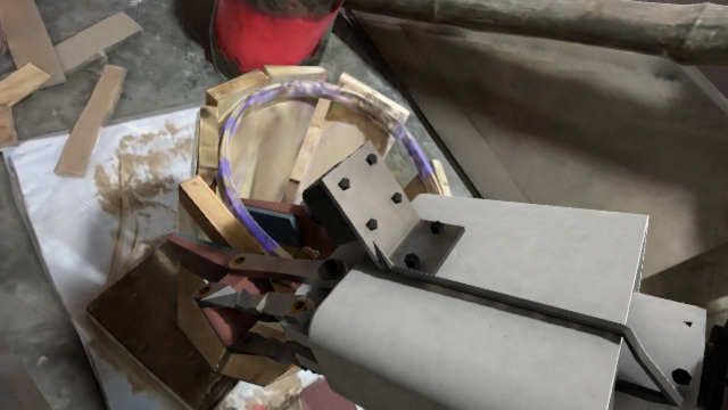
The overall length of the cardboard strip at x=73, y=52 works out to 13.6 centimetres.
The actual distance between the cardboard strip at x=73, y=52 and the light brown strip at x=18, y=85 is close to 9.4 centimetres.
